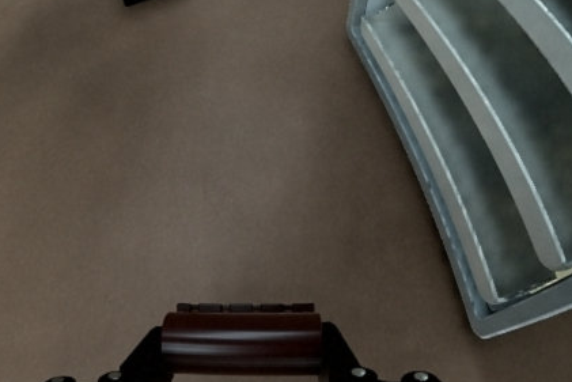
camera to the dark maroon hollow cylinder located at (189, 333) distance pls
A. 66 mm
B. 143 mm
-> B
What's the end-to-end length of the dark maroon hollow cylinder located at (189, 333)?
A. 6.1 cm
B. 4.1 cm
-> A
